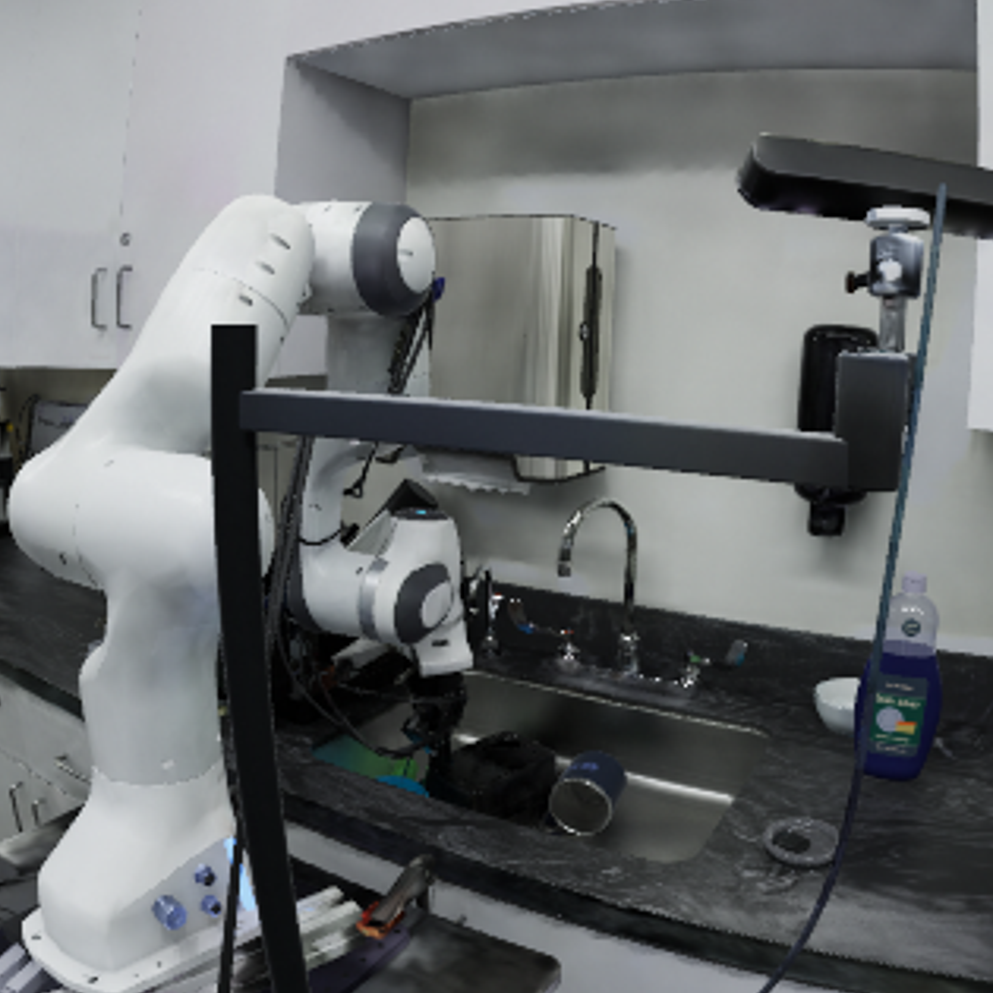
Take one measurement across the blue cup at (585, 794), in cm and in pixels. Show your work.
Physical size: about 12.7 cm
Opposite edges: (567, 832), (606, 753)
Size in pixels = sqrt((606 - 567)^2 + (832 - 753)^2) = 88 px
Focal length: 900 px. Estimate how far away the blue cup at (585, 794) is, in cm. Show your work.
Depth = focal length * physical size / size in pixels = 900 * 12.7 / 88 = 129.9 cm
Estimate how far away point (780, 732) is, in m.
1.21
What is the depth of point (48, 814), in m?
1.27
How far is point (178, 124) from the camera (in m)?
1.29
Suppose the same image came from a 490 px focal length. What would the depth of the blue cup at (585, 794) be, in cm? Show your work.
Depth = focal length * physical size / size in pixels = 490 * 12.7 / 88 = 70.7 cm
